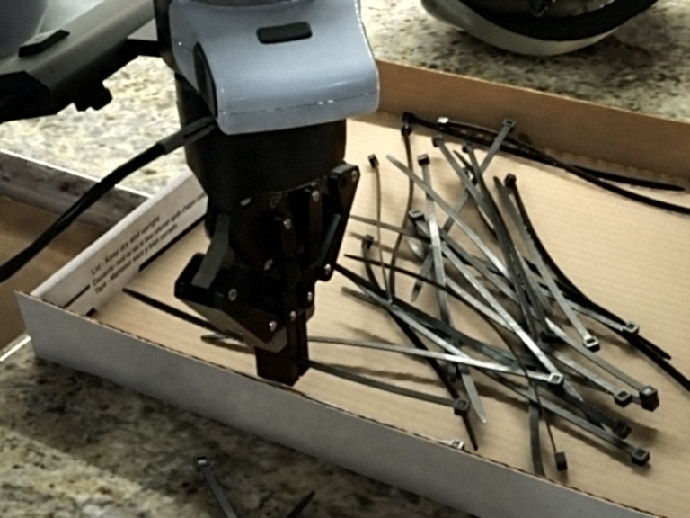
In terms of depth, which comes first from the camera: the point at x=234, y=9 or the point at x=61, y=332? The point at x=234, y=9.
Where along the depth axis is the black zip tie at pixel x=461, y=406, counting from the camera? Approx. 687mm.
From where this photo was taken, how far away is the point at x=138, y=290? Approx. 829mm.
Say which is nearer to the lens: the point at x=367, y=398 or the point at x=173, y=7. The point at x=173, y=7.
